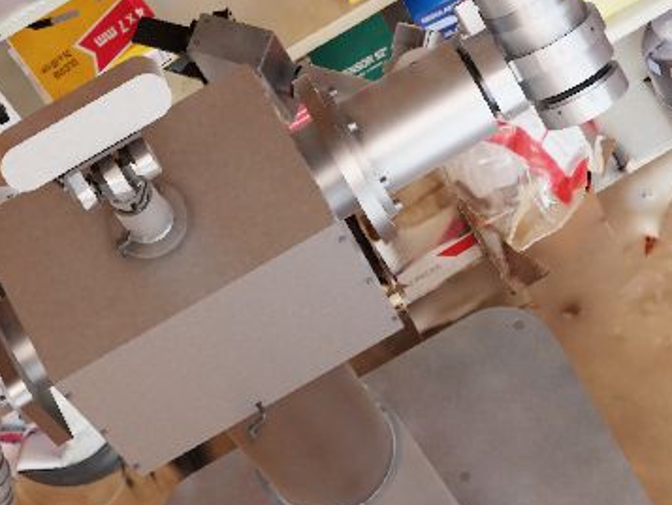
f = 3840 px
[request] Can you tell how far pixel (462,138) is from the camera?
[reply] About 3.35 m.
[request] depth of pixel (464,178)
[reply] Somewhere near 4.64 m.
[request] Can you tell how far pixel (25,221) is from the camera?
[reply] 3.33 m or so.
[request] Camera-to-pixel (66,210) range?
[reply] It's roughly 3.32 m from the lens.
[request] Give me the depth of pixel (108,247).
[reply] It's 3.30 m away.
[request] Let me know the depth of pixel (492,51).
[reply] Estimated at 3.34 m.
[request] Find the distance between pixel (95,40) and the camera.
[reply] Somewhere near 4.02 m.
